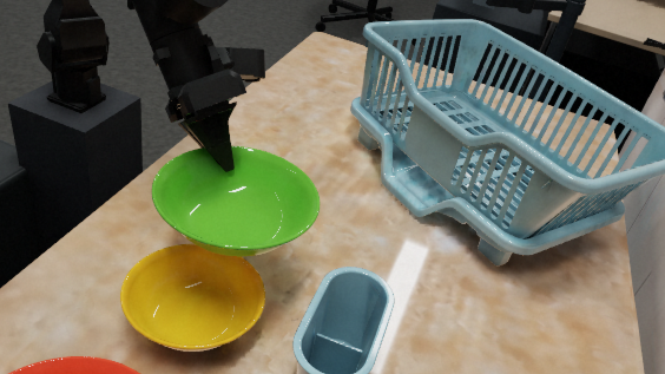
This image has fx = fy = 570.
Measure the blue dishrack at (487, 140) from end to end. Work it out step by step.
Actual size ≈ 45.8 cm
Endpoints: (364, 66), (620, 220)
Apparent size = √((620 − 364)² + (220 − 66)²) = 299 px
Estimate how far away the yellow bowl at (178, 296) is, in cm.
58.6
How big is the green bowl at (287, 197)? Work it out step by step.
Actual size ≈ 16.9 cm
Endpoints: (153, 201), (319, 201)
Apparent size = 319 − 153 = 166 px
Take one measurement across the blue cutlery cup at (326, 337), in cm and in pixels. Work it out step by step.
Actual size ≈ 7.6 cm
Endpoints: (299, 323), (374, 361)
Apparent size = √((374 − 299)² + (361 − 323)²) = 84 px
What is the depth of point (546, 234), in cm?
76.3
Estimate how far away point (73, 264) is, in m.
0.655
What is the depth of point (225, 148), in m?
0.641
